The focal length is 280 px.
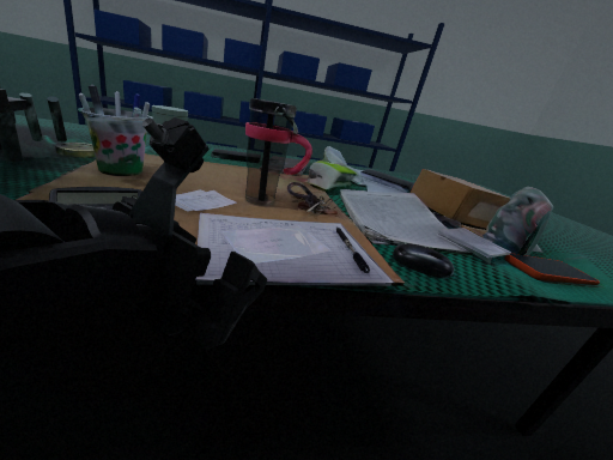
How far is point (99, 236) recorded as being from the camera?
0.140 metres

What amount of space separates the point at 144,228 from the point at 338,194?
0.675 m

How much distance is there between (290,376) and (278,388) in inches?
2.96

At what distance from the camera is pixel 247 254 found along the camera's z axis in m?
0.386

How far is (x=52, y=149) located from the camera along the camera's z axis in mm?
676

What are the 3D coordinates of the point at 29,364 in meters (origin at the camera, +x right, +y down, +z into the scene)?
(-0.974, 0.474, 0.886)

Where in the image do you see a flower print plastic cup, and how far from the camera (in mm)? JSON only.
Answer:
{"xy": [115, 158], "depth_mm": 558}

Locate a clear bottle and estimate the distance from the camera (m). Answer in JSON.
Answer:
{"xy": [268, 164], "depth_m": 0.552}

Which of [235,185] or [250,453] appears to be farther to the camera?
[250,453]

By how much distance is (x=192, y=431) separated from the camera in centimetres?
84.5

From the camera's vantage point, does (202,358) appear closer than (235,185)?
No

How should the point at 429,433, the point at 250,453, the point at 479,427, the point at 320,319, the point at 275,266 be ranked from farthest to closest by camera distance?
1. the point at 320,319
2. the point at 479,427
3. the point at 429,433
4. the point at 250,453
5. the point at 275,266

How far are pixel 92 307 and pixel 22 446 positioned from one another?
1039mm

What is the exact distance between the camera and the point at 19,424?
73.4cm

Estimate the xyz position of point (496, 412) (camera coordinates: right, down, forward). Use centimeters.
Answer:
(74.9, 73.6, 121.3)

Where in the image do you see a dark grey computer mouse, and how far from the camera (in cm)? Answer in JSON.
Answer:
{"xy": [436, 264], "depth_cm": 47.9}

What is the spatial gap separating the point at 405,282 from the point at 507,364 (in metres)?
1.456

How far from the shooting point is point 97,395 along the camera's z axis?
86.0cm

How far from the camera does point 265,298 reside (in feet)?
1.210

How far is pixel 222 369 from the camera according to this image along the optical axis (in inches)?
41.96
